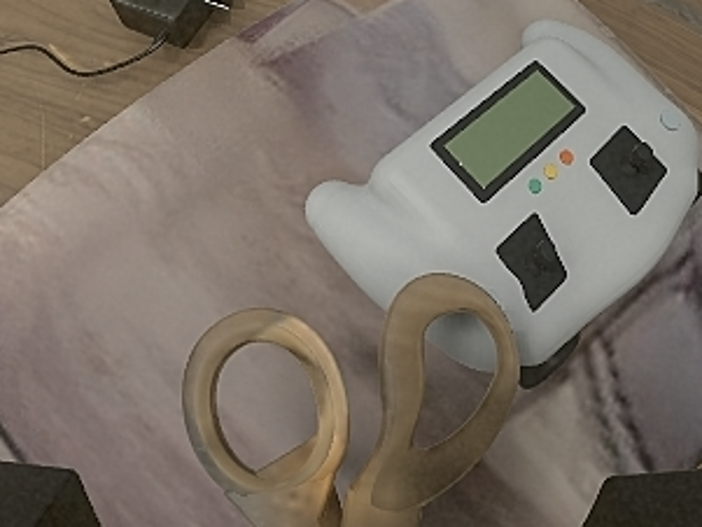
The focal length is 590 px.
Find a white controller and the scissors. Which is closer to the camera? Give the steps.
White controller: pixel (500, 176), depth ≈ 18.3 cm
Scissors: pixel (392, 504), depth ≈ 14.4 cm
Compare the depths: 14.4 < 18.3
Closer: scissors
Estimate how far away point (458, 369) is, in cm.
22.9
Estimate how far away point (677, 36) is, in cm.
27.3
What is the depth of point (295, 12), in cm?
24.7
